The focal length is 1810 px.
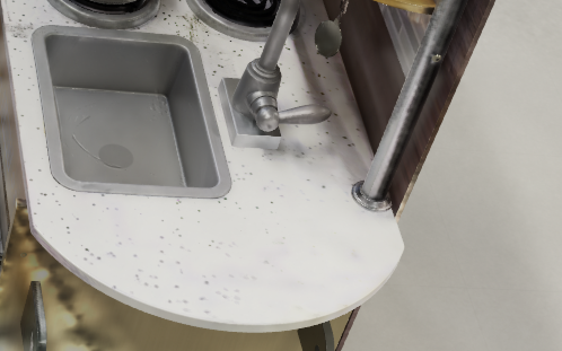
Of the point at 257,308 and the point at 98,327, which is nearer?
the point at 257,308

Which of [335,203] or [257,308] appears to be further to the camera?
[335,203]

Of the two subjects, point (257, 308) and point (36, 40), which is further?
point (36, 40)

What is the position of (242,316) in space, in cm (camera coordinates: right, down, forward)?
(-3.7, 13.4, 172.1)

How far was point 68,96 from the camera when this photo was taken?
198.6cm

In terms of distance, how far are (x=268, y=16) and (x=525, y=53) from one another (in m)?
1.19

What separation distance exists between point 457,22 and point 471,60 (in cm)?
138.2

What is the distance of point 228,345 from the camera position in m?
1.98

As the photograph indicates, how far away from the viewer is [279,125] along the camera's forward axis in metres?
1.94

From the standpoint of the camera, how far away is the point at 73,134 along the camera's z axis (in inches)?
76.50

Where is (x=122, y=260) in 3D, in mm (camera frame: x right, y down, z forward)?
(-152, 81, 1733)

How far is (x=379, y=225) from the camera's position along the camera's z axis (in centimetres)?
186.8

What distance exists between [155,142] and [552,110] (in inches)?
49.17

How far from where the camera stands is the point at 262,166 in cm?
188.6

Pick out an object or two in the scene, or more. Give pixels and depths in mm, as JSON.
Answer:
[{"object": "sink basin", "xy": [158, 84], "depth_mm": 2019}, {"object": "tap lever", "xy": [262, 107], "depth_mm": 1876}, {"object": "hanging round ornament", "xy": [330, 42], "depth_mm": 1948}, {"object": "tap spout", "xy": [280, 34], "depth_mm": 1848}]

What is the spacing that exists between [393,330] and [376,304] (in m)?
0.05

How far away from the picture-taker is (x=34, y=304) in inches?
71.75

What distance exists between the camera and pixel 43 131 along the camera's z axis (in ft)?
6.02
